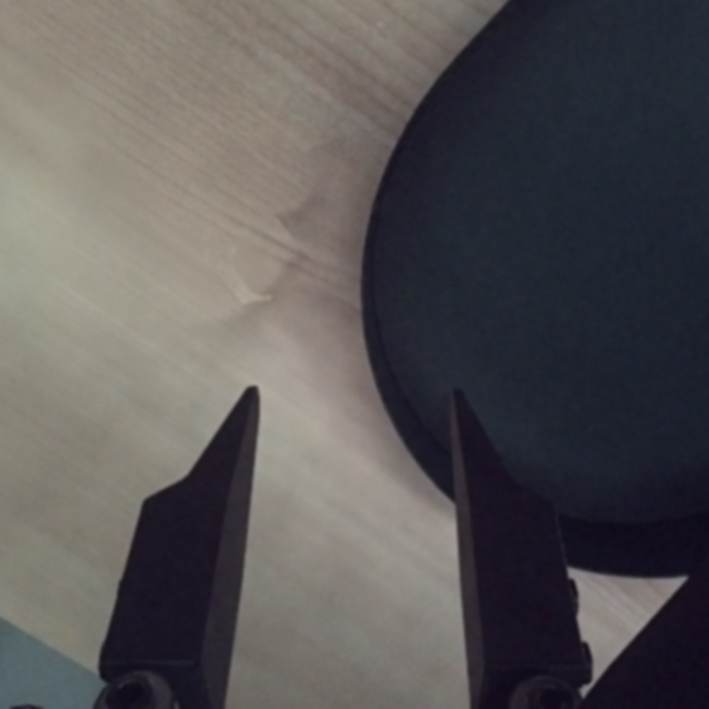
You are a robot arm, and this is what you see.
viewer distance to the surface at column 502, row 98 - 208 mm
gripper lateral delta to the surface at column 558, row 491 - right by 57 mm
Euclidean distance to the surface at column 688, row 116 from fingertips - 124 mm
the surface at column 502, row 98 horizontal side vs hand - right
the surface at column 558, row 491 distance from lens - 236 mm
